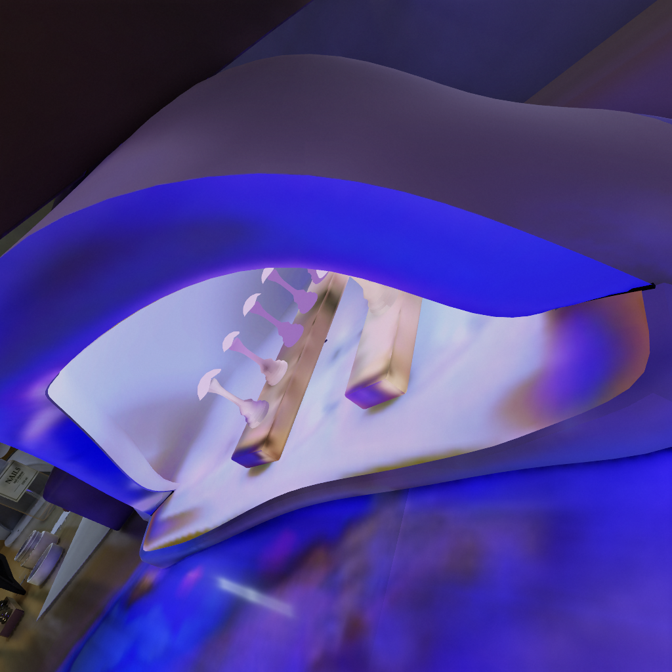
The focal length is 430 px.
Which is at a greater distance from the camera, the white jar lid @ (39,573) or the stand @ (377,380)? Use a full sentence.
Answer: From the camera's viewpoint, the farther of the white jar lid @ (39,573) and the stand @ (377,380) is the white jar lid.
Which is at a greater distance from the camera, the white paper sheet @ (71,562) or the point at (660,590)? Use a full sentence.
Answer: From the camera's viewpoint, the farther of the white paper sheet @ (71,562) and the point at (660,590) is the white paper sheet @ (71,562).
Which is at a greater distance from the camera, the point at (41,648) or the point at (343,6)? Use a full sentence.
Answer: From the camera's viewpoint, the farther of the point at (41,648) and the point at (343,6) is the point at (41,648).
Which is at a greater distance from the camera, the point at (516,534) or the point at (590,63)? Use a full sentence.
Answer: From the camera's viewpoint, the farther of the point at (516,534) and the point at (590,63) is the point at (590,63).
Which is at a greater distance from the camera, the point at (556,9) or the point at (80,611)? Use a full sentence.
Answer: From the camera's viewpoint, the farther of the point at (556,9) and the point at (80,611) is the point at (80,611).
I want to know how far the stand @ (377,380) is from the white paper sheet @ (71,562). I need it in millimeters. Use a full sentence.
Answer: distance from the stand @ (377,380) to the white paper sheet @ (71,562) is roughly 351mm
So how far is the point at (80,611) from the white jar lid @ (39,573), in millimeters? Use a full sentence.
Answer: The straight-line distance between the point at (80,611) and the white jar lid @ (39,573) is 173mm.
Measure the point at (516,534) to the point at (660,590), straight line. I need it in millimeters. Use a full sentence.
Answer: In the real scene, the point at (516,534) and the point at (660,590) are separated by 23mm, point to point.
